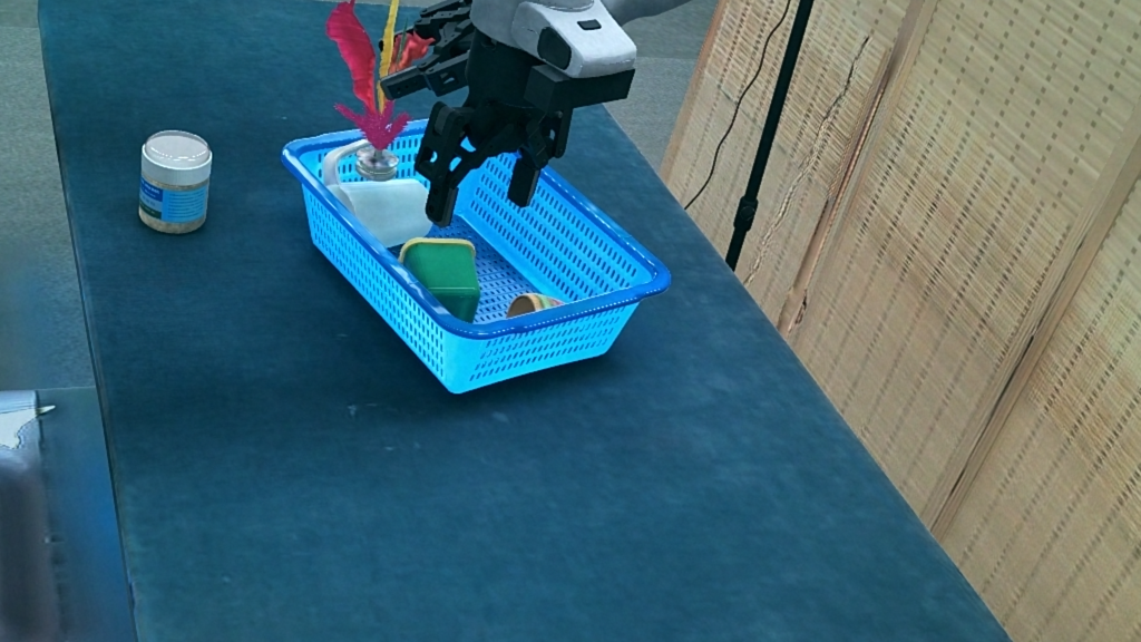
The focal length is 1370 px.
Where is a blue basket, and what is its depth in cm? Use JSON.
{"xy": [470, 354], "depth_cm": 123.0}
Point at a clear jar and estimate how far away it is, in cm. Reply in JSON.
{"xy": [162, 212], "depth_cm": 136.8}
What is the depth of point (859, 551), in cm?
123.0
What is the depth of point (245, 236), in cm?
141.4
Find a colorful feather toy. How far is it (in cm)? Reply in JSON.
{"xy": [367, 167], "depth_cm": 131.4}
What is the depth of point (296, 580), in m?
1.050
